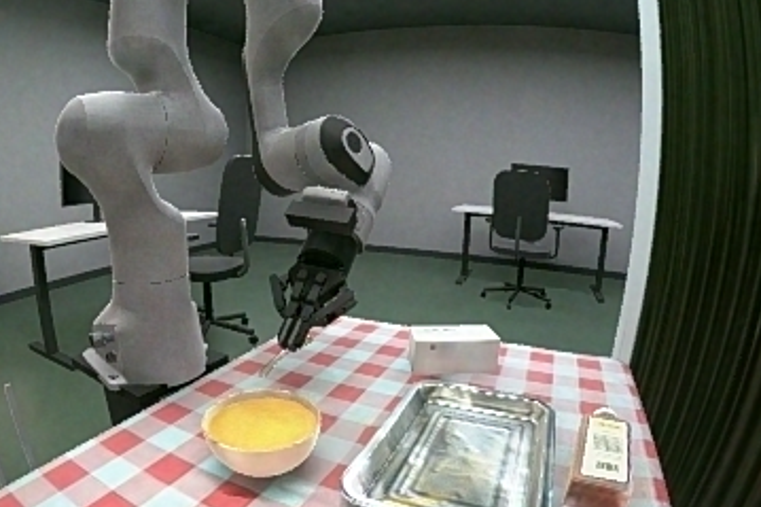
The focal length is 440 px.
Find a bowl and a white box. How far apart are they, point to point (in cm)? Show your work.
Bowl: at (266, 440), depth ≈ 38.9 cm
White box: at (471, 351), depth ≈ 62.7 cm
Gap in the image plane ≈ 25.4 cm
Depth gap = 62.7 - 38.9 = 23.8 cm
Distance = √(gap in the image plane² + depth gap²) = √(25.4² + 23.8²) = 34.8 cm
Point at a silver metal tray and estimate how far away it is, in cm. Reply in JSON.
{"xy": [480, 486], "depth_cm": 38.4}
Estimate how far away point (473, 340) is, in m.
0.623
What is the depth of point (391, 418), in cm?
46.6
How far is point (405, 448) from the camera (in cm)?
45.0
